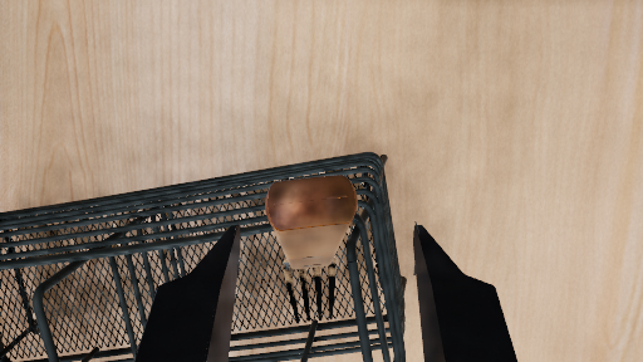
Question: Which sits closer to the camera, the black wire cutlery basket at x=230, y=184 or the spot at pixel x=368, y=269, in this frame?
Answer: Going with the spot at pixel x=368, y=269.

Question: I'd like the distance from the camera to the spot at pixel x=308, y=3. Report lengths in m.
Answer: Maybe 0.327 metres.

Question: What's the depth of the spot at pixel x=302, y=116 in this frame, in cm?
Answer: 33.9 centimetres from the camera.

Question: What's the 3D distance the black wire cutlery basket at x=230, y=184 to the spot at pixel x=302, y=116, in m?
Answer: Approximately 0.060 metres.

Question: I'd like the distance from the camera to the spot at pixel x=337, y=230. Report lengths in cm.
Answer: Around 14.4 centimetres.

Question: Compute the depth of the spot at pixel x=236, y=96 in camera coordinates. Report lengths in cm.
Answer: Somewhere near 34.0 centimetres.

